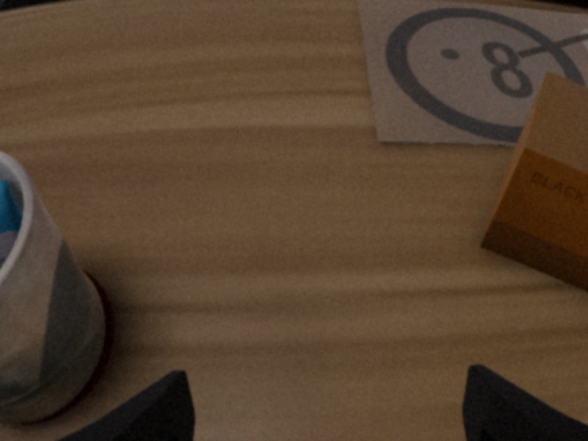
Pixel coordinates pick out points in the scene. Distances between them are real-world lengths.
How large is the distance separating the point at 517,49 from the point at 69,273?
36.8cm

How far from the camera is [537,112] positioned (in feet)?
0.77

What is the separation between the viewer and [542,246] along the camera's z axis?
256mm

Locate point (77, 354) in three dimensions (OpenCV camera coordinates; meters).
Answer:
(-0.095, 0.056, 0.218)

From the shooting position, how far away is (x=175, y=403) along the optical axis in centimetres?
10.2

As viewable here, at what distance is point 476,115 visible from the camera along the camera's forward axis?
1.131 feet

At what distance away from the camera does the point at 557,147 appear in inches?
8.68

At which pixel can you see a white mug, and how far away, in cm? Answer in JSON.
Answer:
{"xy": [31, 372], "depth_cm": 19.3}

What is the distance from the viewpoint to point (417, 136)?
331mm

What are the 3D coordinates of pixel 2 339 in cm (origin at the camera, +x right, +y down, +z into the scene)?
(-10.6, 4.0, 17.1)

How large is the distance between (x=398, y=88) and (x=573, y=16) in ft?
0.75

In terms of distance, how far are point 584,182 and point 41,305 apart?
0.757 feet

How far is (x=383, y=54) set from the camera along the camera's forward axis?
1.263 ft

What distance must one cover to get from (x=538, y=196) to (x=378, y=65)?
182 mm

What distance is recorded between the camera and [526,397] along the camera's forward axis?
0.08 meters
